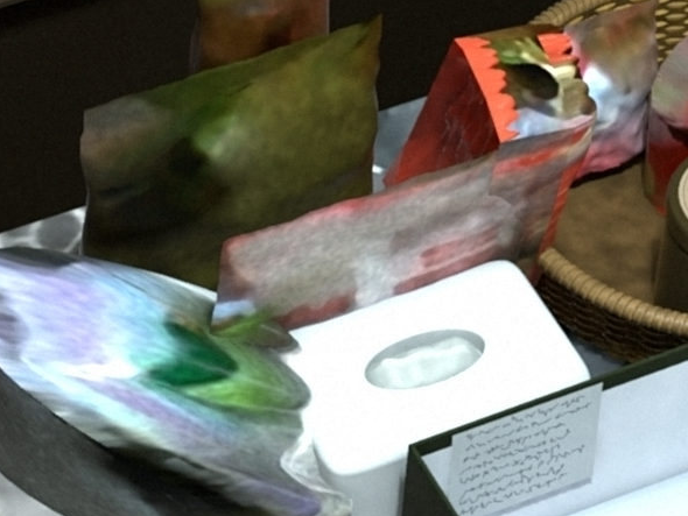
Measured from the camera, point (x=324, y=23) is 2.3 m away.
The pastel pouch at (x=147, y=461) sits 2.2 m from the camera.
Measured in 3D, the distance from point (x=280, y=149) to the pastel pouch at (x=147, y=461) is 0.2 m.
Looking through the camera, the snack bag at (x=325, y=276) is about 2.2 m away.
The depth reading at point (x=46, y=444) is 2.2 m.
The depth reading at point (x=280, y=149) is 2.3 m.
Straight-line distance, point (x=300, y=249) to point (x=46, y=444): 0.2 m.
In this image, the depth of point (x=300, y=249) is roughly 2.2 m.
